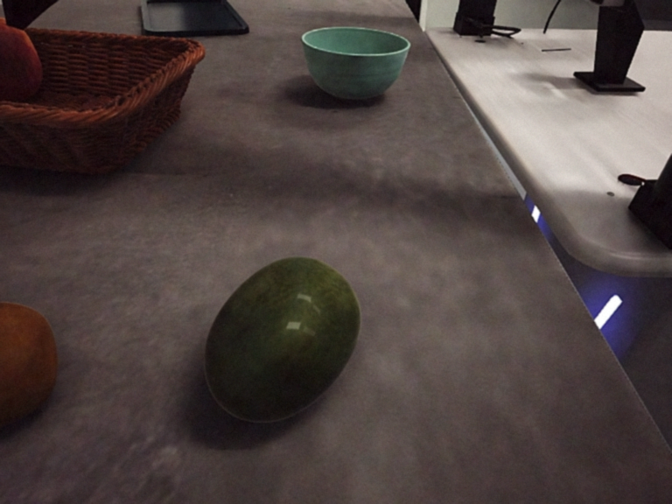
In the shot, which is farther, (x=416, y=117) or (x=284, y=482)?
(x=416, y=117)

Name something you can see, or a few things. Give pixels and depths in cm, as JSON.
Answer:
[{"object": "green fruit", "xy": [257, 374], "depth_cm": 15.8}, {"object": "teal green bowl", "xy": [353, 59], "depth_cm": 43.5}]

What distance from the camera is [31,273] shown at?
0.254 meters

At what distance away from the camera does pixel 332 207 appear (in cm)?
32.4

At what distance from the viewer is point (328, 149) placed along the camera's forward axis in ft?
1.311

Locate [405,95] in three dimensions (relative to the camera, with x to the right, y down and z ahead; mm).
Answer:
(84, -188, 520)

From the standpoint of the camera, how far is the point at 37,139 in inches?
12.37

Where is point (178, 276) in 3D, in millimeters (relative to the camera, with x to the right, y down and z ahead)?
(-94, 15, 258)

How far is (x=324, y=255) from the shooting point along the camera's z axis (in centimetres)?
28.0

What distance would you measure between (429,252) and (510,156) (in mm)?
185

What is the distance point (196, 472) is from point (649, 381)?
0.679 meters

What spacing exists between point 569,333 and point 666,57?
683 mm

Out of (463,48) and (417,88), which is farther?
(463,48)

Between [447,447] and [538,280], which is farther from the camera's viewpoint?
[538,280]

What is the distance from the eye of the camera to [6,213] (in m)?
0.299

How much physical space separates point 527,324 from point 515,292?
25 mm

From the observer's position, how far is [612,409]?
20.3 cm

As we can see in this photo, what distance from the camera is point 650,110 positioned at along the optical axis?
49.6cm
